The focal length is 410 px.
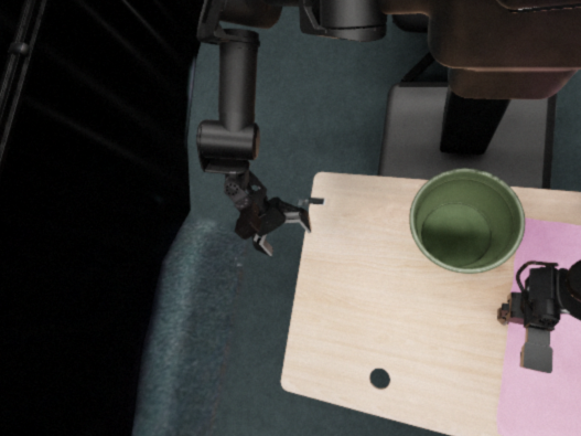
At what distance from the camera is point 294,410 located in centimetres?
165.1

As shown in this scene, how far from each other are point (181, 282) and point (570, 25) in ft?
5.742

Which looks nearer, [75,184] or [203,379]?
[75,184]

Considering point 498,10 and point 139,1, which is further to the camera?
point 139,1

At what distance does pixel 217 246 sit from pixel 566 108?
1.540m

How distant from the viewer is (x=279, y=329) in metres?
1.733

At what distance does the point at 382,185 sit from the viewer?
3.602 feet

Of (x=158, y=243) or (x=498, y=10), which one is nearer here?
(x=498, y=10)

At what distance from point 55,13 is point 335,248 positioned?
1.128m

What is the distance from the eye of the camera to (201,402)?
176.6 centimetres

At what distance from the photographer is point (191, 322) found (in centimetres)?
185.2

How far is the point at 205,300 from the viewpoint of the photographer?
1.854m

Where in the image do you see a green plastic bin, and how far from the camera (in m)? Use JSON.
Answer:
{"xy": [479, 234], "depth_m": 1.003}

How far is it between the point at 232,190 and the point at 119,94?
99.2cm

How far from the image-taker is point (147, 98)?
5.632 feet

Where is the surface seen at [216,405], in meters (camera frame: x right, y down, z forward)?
(-0.319, 0.808, 1.744)

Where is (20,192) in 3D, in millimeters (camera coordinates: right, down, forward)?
(-788, -74, 1167)

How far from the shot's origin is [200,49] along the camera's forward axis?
2.144m
